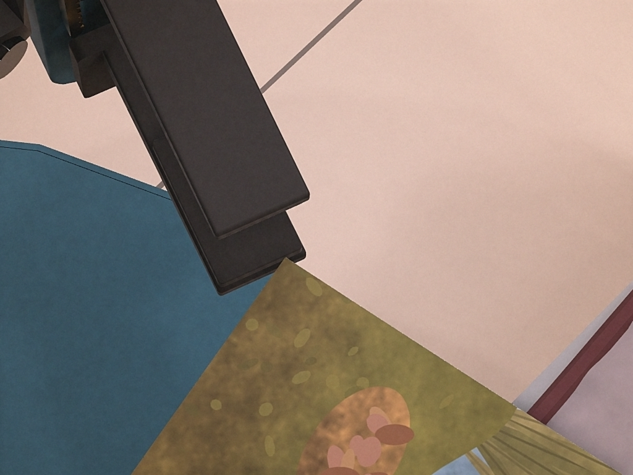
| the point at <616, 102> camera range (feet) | 4.6 |
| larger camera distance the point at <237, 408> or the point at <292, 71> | point at <292, 71> |
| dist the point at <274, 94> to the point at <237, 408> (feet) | 2.8 |
